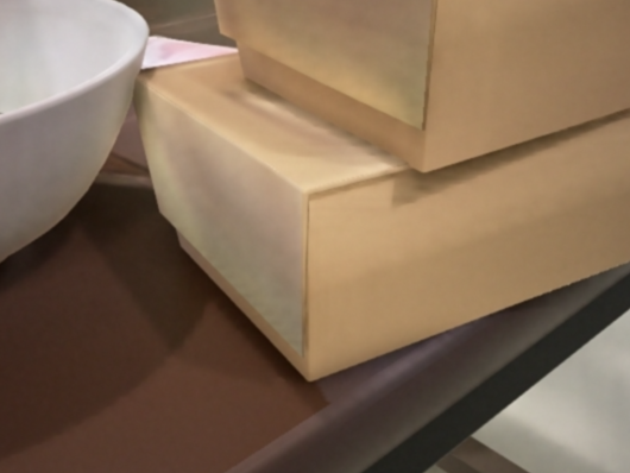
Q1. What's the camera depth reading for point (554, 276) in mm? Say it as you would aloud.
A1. Two hundred one millimetres

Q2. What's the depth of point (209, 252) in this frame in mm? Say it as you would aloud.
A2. One hundred ninety-one millimetres

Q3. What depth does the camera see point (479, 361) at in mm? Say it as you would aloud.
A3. Two hundred two millimetres

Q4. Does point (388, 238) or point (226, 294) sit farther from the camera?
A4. Point (226, 294)

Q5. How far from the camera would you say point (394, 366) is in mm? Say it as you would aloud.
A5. One hundred seventy-seven millimetres

